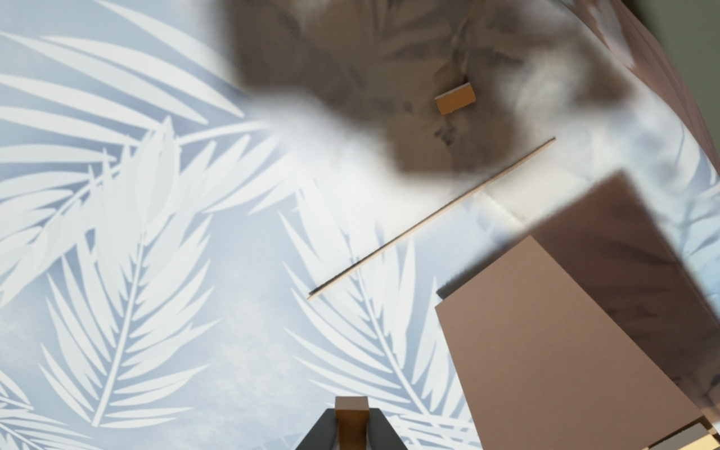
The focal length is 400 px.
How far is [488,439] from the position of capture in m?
0.188

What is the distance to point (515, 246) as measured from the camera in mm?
270

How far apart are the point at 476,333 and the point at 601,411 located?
8.3 centimetres

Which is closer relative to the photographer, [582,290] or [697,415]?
[697,415]

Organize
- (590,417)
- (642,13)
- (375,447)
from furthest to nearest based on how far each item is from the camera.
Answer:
1. (642,13)
2. (590,417)
3. (375,447)

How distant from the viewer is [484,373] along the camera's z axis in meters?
0.215

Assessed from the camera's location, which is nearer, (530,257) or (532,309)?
(532,309)

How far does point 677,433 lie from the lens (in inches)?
5.49

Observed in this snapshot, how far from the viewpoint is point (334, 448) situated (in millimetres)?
103

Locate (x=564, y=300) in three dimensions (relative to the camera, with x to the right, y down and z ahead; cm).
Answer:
(10.8, 4.0, 21.2)

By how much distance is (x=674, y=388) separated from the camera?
15.0 centimetres

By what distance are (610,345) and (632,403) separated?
0.027 meters

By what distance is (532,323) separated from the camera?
0.708 ft

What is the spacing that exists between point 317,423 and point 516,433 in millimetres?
114

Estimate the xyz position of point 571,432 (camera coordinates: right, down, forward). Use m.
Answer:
(0.087, 0.085, 0.164)

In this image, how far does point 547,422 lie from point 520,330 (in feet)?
0.174

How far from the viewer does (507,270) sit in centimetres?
25.9
